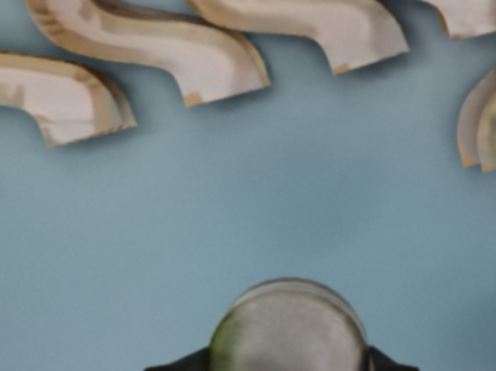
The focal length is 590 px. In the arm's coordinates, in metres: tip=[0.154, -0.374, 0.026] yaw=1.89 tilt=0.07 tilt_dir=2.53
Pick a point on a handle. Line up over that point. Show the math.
Handle: pixel (457, 2)
Spot straight below the gripper: (293, 286)
Error right in the picture ≈ 0.073 m
Error up in the picture ≈ 0.133 m
Picture right, in the arm's axes = (cos(yaw), sin(yaw)) = (cos(1.89), sin(1.89)) = (-0.314, 0.949)
Picture up, in the arm's axes = (-sin(yaw), cos(yaw)) = (-0.949, -0.314)
Move = error right × picture right + error up × picture up = 0.073 × (-0.314, 0.949) + 0.133 × (-0.949, -0.314) = (-0.149, 0.028) m
Goal = tip + move = (0.154, -0.374) + (-0.149, 0.028) = (0.005, -0.346) m
Distance to move = √((-0.149)² + 0.028²) = 0.152 m
Lined up already (within 0.02 m)? 0.152 ≥ 0.02, so no
